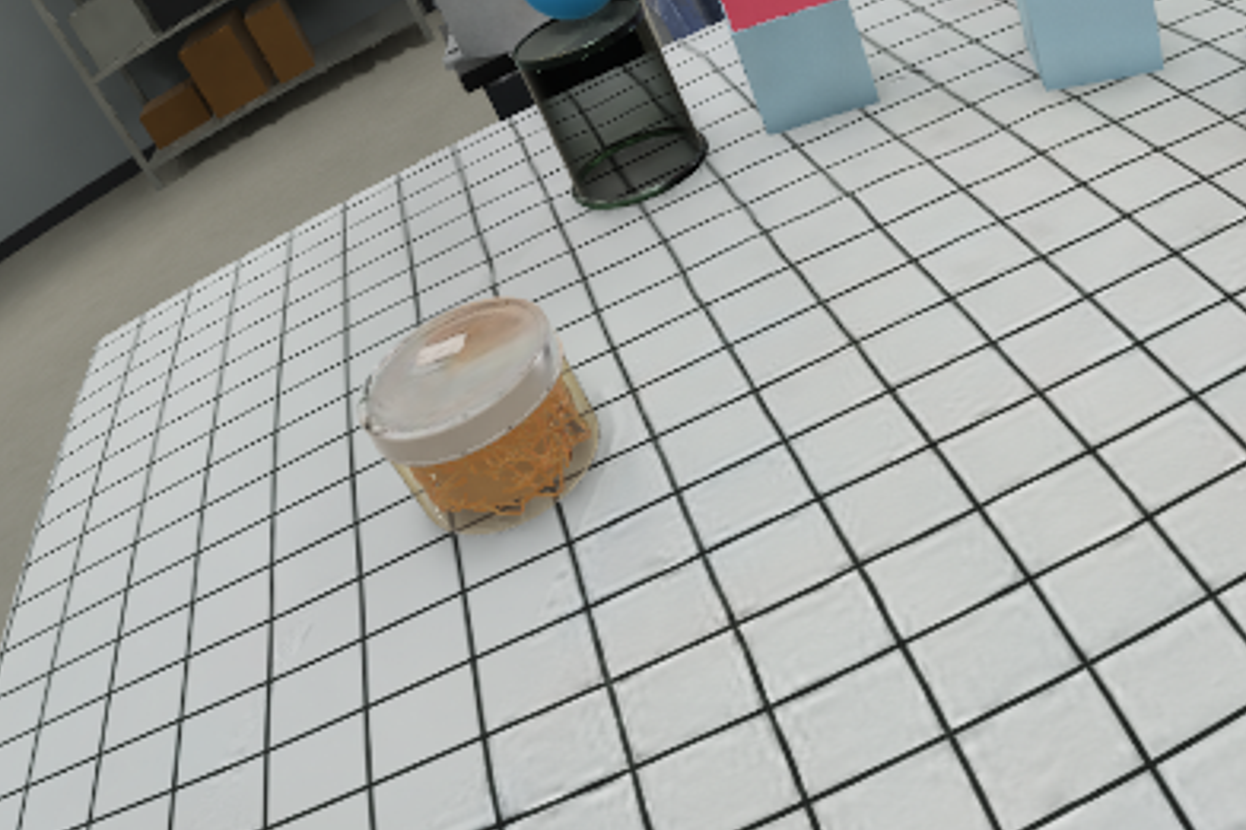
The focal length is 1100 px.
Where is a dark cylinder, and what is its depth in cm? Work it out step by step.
Pixel: (583, 93)
Edge pixels: (549, 131), (673, 78)
Apparent size = √((673 − 549)² + (131 − 78)²) = 135 px
Actual size ≈ 7.7 cm
Distance = focal length × actual size ÷ apparent size = 1100 × 7.7 ÷ 135 = 62.7 cm
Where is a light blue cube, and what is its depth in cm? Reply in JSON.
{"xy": [1066, 39], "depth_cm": 51.4}
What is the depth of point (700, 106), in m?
0.69
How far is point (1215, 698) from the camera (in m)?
0.28
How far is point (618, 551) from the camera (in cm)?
42.7
